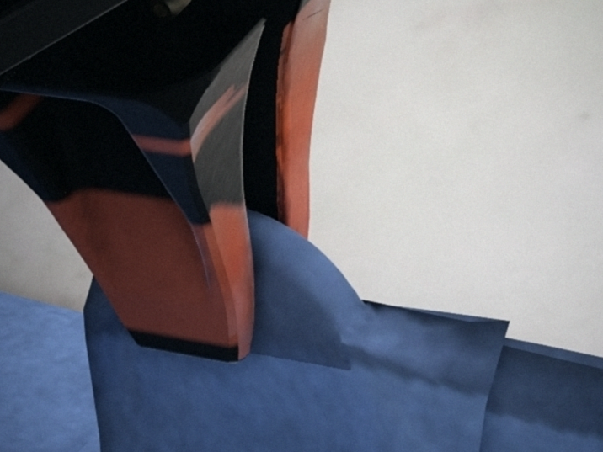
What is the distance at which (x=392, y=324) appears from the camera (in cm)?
43.0

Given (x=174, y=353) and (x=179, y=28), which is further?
(x=174, y=353)

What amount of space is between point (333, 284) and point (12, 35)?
0.10 meters

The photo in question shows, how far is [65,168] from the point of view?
0.42 m

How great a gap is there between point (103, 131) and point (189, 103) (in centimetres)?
3.8

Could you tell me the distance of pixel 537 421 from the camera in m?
0.43

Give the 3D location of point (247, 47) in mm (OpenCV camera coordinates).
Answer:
(-8, -27, 387)

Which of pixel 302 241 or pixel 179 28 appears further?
pixel 302 241

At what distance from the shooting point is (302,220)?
1.439 feet

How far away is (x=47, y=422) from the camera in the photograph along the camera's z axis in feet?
1.70

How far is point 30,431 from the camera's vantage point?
516mm

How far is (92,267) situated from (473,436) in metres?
0.07

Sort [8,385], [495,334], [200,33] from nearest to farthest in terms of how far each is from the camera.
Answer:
1. [200,33]
2. [495,334]
3. [8,385]

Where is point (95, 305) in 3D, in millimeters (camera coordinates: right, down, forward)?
(-37, 14, 457)

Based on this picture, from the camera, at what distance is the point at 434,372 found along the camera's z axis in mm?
428

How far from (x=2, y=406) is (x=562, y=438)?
140mm

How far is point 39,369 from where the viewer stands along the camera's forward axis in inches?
21.03

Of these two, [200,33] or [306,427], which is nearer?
[200,33]

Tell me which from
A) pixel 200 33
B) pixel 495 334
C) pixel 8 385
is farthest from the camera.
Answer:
pixel 8 385

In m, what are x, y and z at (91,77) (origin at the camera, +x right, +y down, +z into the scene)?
(-0.031, -0.022, 0.380)

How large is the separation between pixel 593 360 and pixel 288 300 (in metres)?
0.05

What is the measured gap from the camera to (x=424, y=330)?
429mm

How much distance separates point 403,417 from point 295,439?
0.079ft
